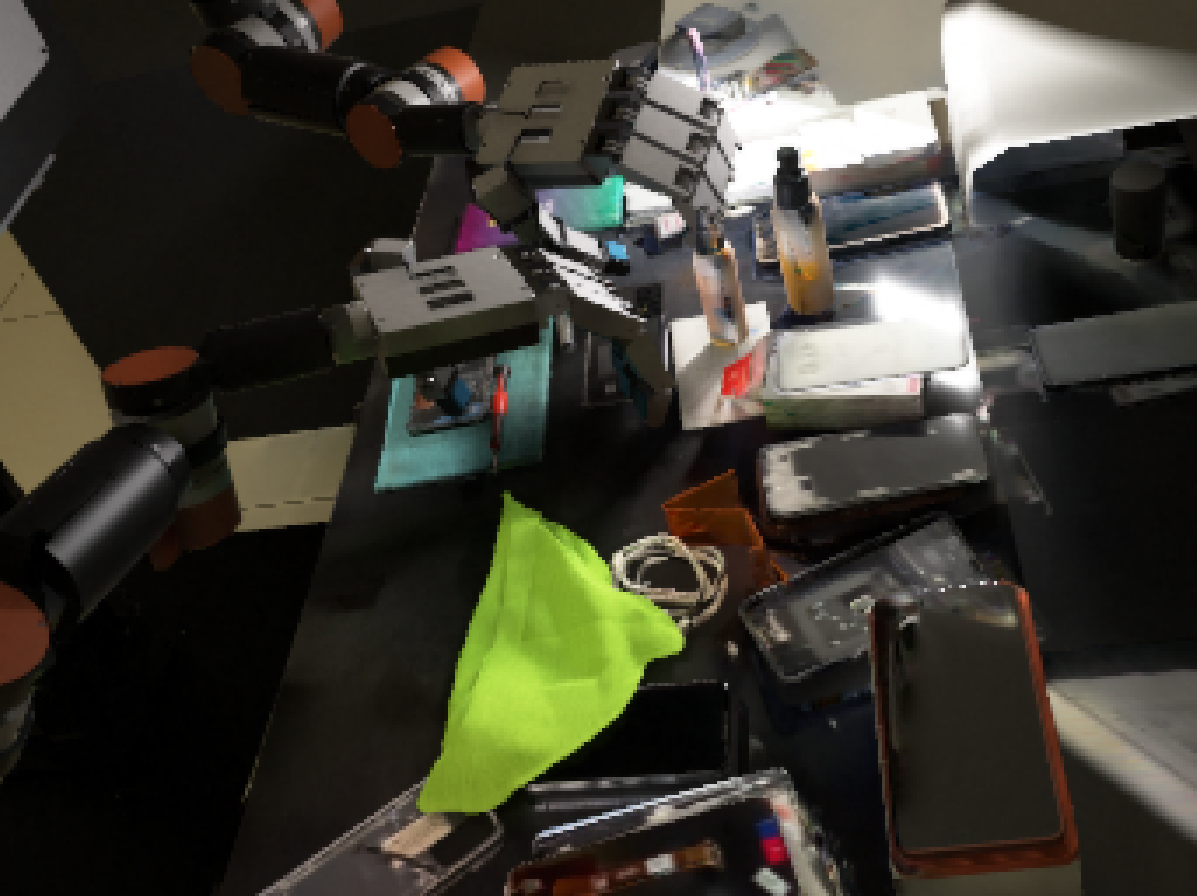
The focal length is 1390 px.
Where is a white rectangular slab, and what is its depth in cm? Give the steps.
Pixel: (890, 348)
Edges: (724, 372), (969, 337)
Apparent size = sqrt((969 - 724)^2 + (372 - 337)^2) = 247 px
Physical size: about 19.5 cm
Depth = focal length * physical size / apparent size = 1390 * 19.5 / 247 = 109.7 cm
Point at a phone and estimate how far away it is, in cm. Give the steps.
Pixel: (950, 740)
Edges: (885, 728), (1042, 712)
Apparent size = sqrt((1042 - 885)^2 + (728 - 712)^2) = 158 px
Physical size: about 8.0 cm
Depth = focal length * physical size / apparent size = 1390 * 8.0 / 158 = 70.4 cm
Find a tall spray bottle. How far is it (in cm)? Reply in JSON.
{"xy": [799, 250], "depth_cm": 111.1}
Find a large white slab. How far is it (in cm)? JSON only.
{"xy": [880, 36], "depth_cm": 139.2}
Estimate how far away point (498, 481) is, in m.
1.106
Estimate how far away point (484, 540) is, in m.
1.060
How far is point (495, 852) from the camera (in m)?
0.855
